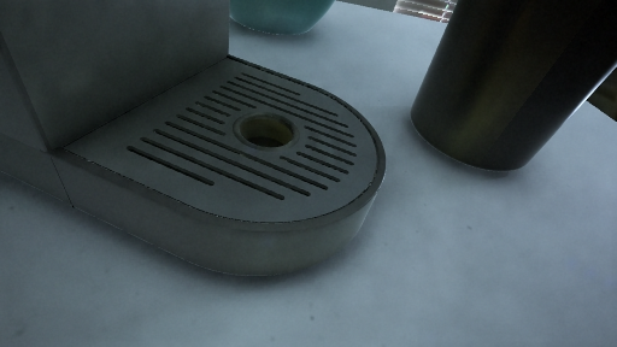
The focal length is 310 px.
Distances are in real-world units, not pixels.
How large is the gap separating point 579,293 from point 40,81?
21.6 cm

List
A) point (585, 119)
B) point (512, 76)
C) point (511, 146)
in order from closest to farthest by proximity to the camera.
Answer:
1. point (512, 76)
2. point (511, 146)
3. point (585, 119)

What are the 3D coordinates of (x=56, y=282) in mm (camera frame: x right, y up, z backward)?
(-81, -35, -100)

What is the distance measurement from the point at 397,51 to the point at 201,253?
0.311m

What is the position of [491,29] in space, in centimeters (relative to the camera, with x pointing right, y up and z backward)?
(8.9, 7.1, -15.3)

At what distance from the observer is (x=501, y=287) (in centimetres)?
13.2

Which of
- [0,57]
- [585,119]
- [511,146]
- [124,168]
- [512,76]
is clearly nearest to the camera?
[0,57]

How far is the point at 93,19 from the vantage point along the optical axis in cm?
9.8

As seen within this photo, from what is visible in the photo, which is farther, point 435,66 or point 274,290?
point 435,66

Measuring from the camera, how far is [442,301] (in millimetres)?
121

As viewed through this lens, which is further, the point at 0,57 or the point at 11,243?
the point at 11,243

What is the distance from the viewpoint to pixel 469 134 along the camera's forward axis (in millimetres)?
180

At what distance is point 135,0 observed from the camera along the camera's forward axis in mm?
109

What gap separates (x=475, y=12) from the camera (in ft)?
0.522

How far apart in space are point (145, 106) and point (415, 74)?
0.809 ft

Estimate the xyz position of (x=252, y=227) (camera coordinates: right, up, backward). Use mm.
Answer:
(-17, -16, -94)

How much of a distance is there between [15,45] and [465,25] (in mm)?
185

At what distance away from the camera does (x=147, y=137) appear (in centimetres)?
11.5

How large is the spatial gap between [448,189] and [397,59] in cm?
18.9

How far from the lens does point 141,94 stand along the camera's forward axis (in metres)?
0.128

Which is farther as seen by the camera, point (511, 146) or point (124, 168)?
point (511, 146)

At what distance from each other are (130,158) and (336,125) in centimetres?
8.5

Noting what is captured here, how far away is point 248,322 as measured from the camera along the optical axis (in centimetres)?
10.2
